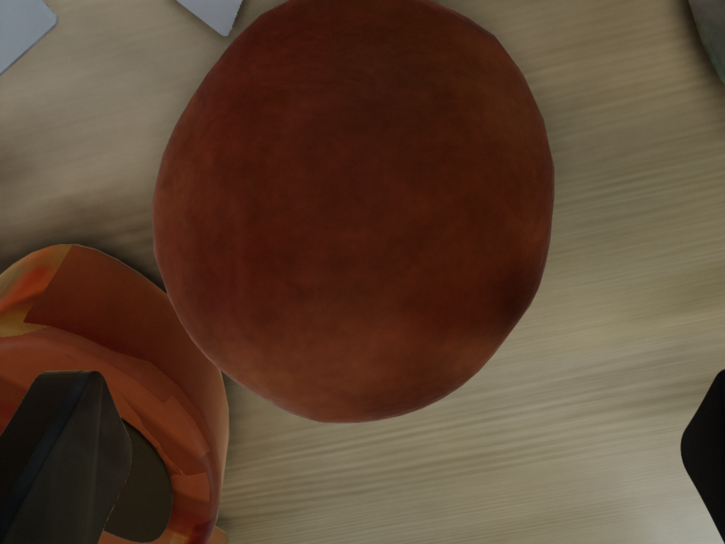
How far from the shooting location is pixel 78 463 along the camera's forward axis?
0.073m

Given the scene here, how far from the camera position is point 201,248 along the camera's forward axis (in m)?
0.088

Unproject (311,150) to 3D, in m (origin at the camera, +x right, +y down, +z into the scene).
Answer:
(-0.007, -0.017, 0.080)

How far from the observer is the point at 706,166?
154 mm

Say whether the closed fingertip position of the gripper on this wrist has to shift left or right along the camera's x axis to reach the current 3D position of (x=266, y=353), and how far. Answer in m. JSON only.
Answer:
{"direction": "left", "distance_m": 0.022}

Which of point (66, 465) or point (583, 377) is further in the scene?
point (583, 377)

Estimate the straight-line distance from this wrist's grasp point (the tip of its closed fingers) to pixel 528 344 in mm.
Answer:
112

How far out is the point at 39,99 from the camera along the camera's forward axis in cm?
13.1

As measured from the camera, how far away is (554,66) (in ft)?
0.439

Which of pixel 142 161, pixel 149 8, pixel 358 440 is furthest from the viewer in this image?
pixel 358 440

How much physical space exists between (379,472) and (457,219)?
18.2 cm

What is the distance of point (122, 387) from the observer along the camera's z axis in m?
0.140

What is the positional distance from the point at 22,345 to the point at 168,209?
0.059 metres

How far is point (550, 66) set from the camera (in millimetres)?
134

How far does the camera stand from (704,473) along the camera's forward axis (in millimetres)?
84

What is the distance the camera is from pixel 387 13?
0.288 ft

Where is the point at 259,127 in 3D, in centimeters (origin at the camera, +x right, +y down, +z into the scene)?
(-1.5, -2.1, 8.3)

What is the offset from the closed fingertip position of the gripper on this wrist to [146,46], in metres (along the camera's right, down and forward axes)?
(-0.054, -0.060, 0.029)

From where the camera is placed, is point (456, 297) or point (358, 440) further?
point (358, 440)

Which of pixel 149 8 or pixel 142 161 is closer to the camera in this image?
pixel 149 8

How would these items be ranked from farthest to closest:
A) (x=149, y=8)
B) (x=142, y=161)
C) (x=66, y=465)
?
(x=142, y=161) > (x=149, y=8) > (x=66, y=465)

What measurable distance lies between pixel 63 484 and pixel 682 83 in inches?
5.90

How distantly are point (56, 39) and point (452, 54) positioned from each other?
88 millimetres

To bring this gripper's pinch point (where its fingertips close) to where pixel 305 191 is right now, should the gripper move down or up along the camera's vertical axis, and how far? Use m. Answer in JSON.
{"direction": "up", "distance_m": 0.022}

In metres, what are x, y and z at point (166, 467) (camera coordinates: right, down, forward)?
(-0.056, 0.055, 0.164)

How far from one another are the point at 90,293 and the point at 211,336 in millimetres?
64

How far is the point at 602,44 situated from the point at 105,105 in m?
0.114
